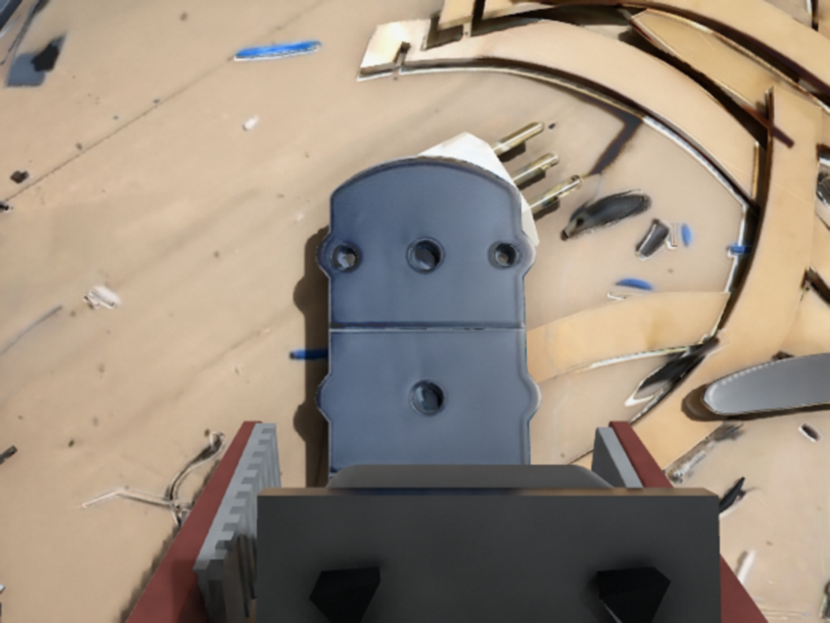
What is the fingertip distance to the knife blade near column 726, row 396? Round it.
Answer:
Approximately 8 centimetres
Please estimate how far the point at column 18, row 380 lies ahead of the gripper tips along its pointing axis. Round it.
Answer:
Approximately 4 centimetres
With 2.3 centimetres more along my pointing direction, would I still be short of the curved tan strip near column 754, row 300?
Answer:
Yes
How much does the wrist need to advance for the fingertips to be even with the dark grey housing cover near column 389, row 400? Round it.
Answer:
Approximately 2 centimetres
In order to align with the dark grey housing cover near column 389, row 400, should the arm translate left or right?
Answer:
Left
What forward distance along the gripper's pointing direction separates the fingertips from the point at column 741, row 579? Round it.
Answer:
Approximately 2 centimetres
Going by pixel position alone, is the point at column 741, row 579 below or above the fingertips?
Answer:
Below
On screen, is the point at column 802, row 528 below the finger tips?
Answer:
Yes
